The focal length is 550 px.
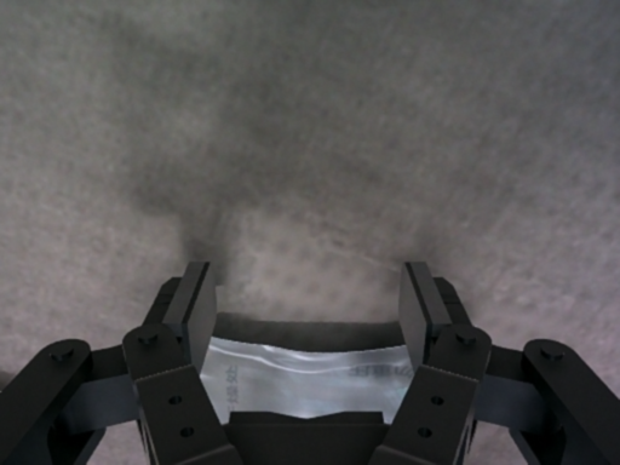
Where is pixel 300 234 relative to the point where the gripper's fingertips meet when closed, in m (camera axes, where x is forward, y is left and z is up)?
(0.002, 0.002, 0.018)

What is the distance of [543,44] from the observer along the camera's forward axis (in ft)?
0.486

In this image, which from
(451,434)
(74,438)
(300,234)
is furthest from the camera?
(300,234)

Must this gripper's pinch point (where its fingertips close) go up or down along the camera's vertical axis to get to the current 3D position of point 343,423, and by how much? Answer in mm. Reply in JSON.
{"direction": "down", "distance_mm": 20}

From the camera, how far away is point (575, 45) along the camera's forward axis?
0.486ft

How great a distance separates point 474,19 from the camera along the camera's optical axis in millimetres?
145

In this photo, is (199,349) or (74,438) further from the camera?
(199,349)

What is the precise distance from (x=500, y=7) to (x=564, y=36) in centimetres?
2.0

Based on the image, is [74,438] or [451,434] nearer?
[451,434]

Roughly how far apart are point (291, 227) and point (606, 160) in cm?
9.8

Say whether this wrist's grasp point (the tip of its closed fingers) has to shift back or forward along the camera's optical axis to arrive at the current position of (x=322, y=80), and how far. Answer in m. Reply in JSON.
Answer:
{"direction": "back", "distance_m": 0.022}

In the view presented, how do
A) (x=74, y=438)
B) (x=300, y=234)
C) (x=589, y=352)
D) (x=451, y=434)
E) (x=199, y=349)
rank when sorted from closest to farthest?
1. (x=451, y=434)
2. (x=74, y=438)
3. (x=199, y=349)
4. (x=300, y=234)
5. (x=589, y=352)

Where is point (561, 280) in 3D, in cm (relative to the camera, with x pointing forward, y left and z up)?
(18.5, -8.5, -1.6)

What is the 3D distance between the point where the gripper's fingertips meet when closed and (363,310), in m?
0.027

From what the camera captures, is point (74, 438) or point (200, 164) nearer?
point (74, 438)

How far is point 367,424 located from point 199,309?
64mm

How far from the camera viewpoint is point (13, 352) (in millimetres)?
200

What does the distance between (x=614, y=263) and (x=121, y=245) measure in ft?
0.535

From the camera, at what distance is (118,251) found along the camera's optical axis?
0.588ft

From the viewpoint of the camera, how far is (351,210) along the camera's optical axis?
17.2 centimetres

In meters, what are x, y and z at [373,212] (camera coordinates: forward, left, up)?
(0.173, -0.020, 0.006)

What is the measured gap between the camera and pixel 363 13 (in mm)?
144

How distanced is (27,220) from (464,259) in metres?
0.142

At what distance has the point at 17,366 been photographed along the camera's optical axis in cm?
20.3

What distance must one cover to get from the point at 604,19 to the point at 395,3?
0.184 feet

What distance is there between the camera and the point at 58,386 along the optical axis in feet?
0.378

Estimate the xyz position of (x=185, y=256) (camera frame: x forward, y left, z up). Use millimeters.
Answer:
(180, 41, -8)
